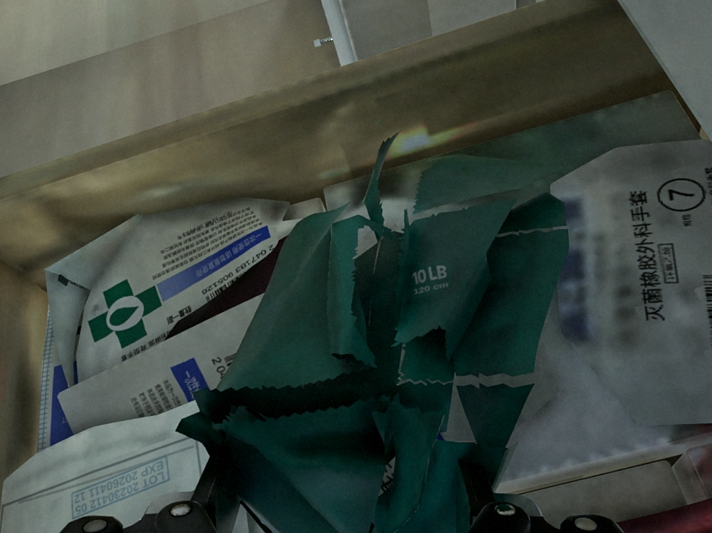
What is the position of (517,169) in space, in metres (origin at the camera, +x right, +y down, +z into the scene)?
(0.065, -0.039, 0.260)

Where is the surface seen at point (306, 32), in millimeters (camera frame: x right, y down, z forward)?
(-118, -563, 1568)

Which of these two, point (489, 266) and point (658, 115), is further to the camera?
point (658, 115)

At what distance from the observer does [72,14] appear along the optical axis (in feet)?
5.93

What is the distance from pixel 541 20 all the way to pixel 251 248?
17.5 cm

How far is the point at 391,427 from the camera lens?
0.586 ft

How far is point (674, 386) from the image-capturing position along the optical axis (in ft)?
0.84

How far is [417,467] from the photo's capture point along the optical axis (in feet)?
0.56

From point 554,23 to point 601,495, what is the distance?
207mm

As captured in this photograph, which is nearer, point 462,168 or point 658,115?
point 462,168

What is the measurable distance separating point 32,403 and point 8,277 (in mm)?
70

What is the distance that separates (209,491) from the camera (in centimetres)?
17.4

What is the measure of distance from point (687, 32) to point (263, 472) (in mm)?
164

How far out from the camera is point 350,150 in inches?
13.47

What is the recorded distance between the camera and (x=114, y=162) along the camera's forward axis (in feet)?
1.04

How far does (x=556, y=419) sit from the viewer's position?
10.43 inches

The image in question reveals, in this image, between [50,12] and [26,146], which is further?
[50,12]
